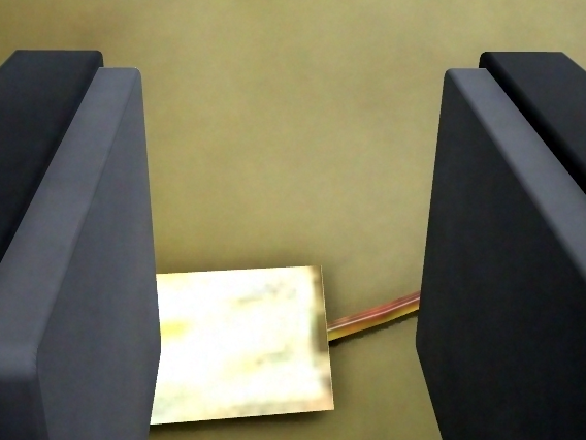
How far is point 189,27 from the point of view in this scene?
14.6 centimetres

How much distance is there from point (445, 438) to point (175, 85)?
9.4 centimetres

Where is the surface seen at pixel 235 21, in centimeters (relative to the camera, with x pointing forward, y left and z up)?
(14.7, 1.0, 3.5)

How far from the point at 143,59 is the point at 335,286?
0.051 m

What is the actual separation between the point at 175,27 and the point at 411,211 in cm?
5.2

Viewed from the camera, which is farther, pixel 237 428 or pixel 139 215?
pixel 237 428

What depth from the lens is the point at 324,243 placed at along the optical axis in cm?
14.0

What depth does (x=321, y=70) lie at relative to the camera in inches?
5.80

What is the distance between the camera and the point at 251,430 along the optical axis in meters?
0.131

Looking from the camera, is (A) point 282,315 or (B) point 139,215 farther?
(A) point 282,315

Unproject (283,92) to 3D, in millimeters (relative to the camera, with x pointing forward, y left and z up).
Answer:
(145, 2, 22)

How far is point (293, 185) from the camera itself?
0.465 feet

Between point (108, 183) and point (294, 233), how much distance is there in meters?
0.092

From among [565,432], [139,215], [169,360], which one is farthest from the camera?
[169,360]

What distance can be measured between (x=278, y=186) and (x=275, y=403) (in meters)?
0.036

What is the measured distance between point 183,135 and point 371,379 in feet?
0.169

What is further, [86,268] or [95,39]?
[95,39]

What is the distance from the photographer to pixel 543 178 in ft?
0.152

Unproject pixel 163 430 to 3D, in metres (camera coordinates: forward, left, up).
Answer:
(0.129, 0.020, -0.033)

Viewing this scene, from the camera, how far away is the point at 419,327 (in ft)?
0.244

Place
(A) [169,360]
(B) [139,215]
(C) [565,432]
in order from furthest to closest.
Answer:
(A) [169,360] > (B) [139,215] > (C) [565,432]

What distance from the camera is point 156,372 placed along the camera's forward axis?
0.233 feet

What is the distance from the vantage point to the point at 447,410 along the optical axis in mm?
64
